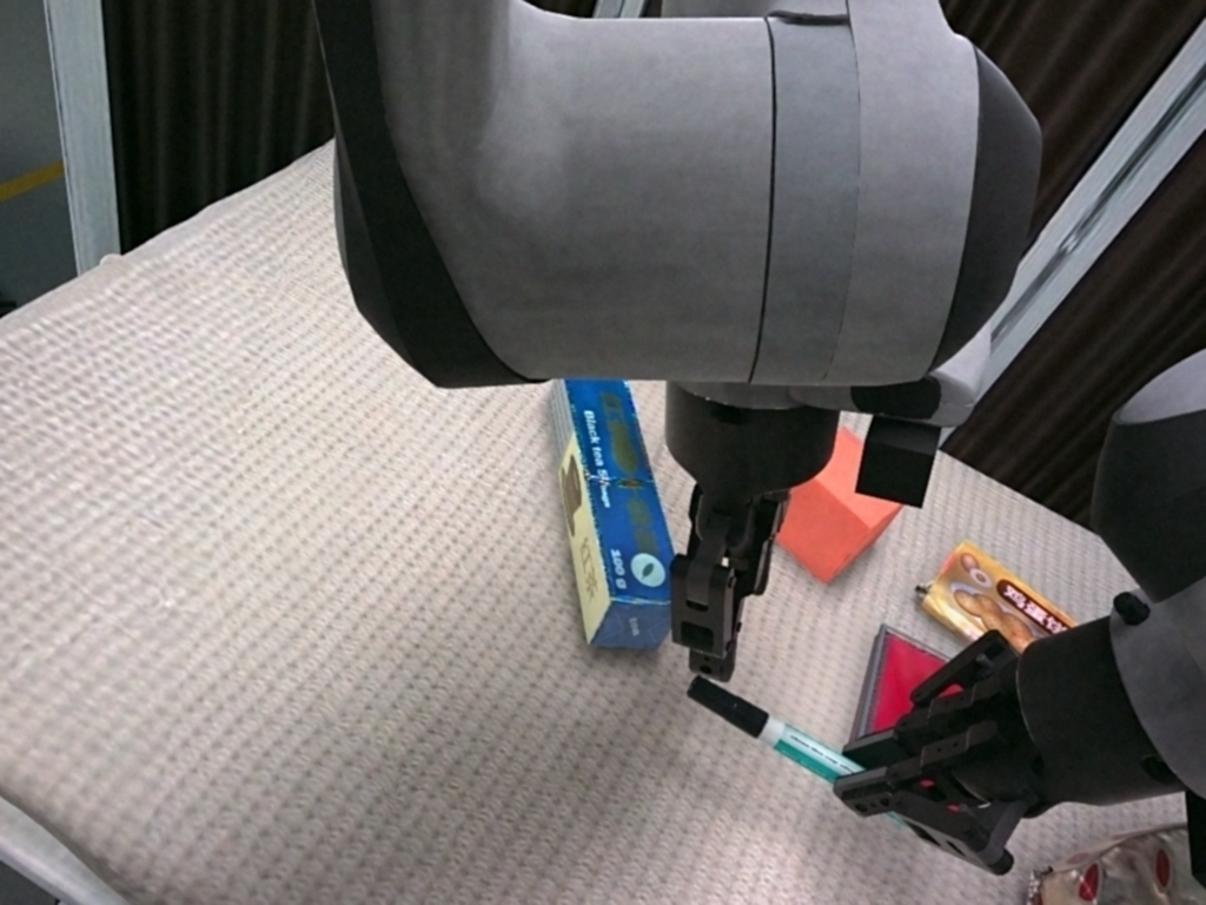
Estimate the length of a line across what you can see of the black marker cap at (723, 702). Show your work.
True size ≈ 4.5 cm
Edges: (691, 683), (764, 727)
Size in pixels = sqrt((764 - 691)^2 + (727 - 683)^2) = 85 px
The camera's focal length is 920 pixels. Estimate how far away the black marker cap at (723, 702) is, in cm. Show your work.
Depth = focal length * true size / size in pixels = 920 * 4.5 / 85 = 48.7 cm
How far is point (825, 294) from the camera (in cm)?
21.7
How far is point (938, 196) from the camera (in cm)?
20.6
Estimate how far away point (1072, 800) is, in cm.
39.5
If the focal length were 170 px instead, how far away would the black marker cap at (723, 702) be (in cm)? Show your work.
Depth = focal length * true size / size in pixels = 170 * 4.5 / 85 = 9.0 cm
